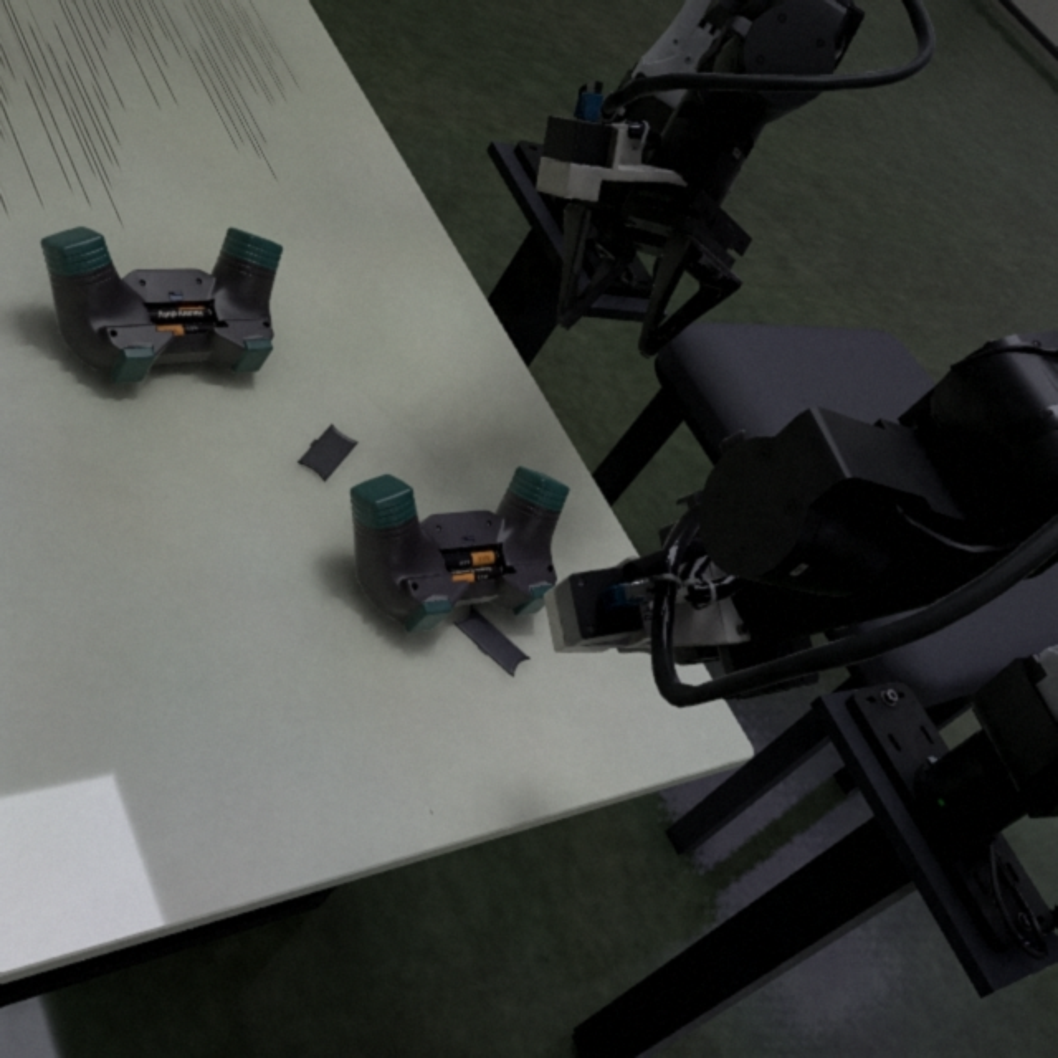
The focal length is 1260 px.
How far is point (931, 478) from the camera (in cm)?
50.9
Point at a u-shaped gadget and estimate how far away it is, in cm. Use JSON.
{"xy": [86, 283], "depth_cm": 75.1}
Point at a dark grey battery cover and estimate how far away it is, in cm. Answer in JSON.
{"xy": [481, 638], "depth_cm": 79.6}
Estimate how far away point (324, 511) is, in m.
0.802
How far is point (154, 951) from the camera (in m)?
1.023
